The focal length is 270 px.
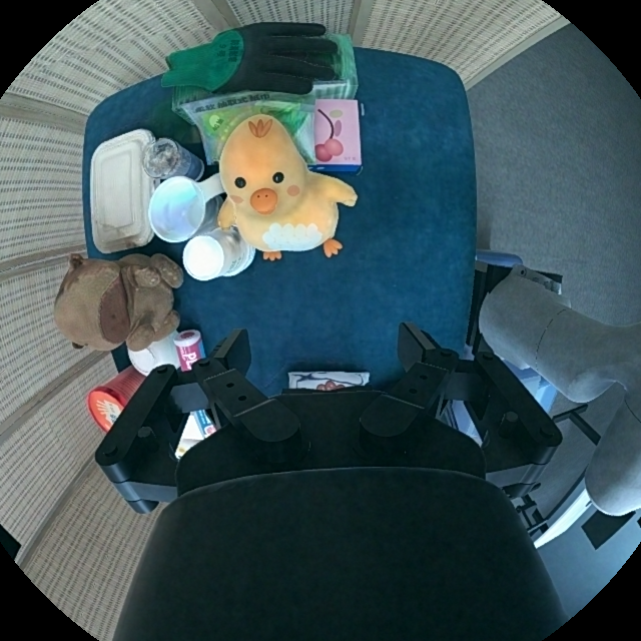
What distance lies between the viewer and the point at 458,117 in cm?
30.8

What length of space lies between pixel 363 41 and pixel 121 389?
1114mm

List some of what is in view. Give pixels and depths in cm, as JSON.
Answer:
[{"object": "yellow plush toy", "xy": [262, 176], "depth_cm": 23.2}, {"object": "brown capybara plush", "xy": [103, 291], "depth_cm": 21.4}]

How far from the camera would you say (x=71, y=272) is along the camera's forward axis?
0.669 ft

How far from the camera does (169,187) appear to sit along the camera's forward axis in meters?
0.267

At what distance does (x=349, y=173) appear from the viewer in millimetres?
345

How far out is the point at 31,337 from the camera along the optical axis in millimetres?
541

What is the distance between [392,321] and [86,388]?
1284 millimetres

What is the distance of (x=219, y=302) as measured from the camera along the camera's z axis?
0.406 m

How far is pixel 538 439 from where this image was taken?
0.170 feet

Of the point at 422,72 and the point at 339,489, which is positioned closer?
the point at 339,489

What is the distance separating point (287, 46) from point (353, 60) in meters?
0.084

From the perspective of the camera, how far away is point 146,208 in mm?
294

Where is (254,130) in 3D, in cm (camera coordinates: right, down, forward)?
(-6.2, -18.1, 20.6)

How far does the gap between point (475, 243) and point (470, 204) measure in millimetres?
66

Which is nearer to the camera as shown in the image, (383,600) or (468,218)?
(383,600)

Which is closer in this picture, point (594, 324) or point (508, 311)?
point (594, 324)

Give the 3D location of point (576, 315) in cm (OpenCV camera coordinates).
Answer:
(33.6, -0.6, 23.9)
